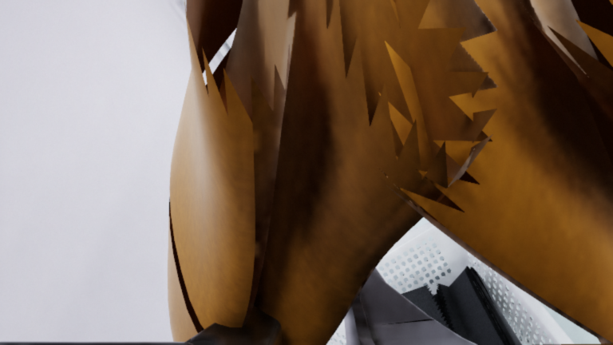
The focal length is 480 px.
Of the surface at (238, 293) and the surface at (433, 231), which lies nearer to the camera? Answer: surface at (238, 293)
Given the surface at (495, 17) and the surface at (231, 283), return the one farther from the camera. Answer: surface at (231, 283)
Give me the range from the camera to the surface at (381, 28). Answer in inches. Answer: 2.2
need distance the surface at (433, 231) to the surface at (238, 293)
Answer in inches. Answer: 25.7
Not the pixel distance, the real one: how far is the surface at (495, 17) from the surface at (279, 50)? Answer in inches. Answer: 0.8
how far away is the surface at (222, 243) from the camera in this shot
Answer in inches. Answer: 2.6
